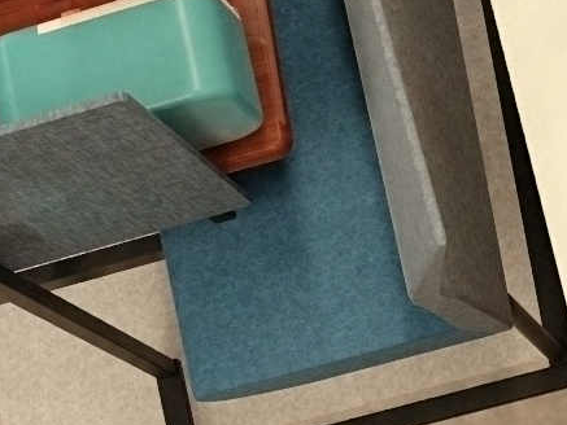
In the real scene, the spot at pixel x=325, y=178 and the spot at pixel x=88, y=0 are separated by 30 cm, point to point.
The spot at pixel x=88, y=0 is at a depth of 254 cm.
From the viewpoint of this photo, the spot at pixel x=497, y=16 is 240 cm away.
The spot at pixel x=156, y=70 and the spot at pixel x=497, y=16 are 31 cm apart.
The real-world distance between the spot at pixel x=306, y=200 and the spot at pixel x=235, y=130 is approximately 24 cm.
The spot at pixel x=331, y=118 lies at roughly 266 cm from the camera.
